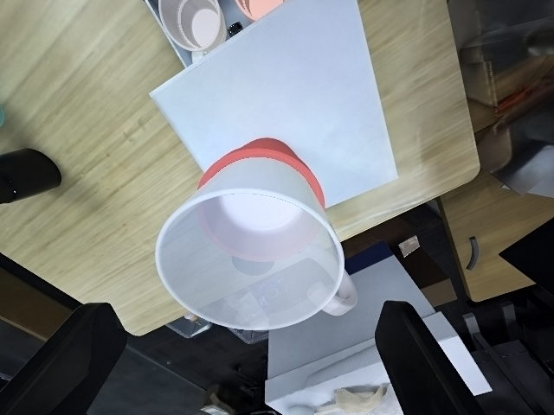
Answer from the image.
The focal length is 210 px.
Operator: Guess how far the black cup seen at <17, 173> is from the lens. (in m)
Robot: 0.318m
Operator: Report the depth value at the white cup seen at <254, 258>. (in m)
Robot: 0.136m
Operator: which is deeper the spot at pixel <442, 360> or the spot at pixel <289, 54>
Robot: The spot at pixel <289, 54>
Operator: Of the spot at pixel <313, 47> and the spot at pixel <473, 73>, which one is farther from the camera?
Robot: The spot at pixel <473, 73>
Operator: camera to the spot at pixel <166, 109> distance pls
(in m)
Robot: 0.175m
Operator: How much distance separates the camera from the spot at pixel <503, 262>? (in m)
Robot: 0.687m
Operator: how far away is the spot at pixel <331, 159> from the camera in this shot
(in m)
Robot: 0.193m
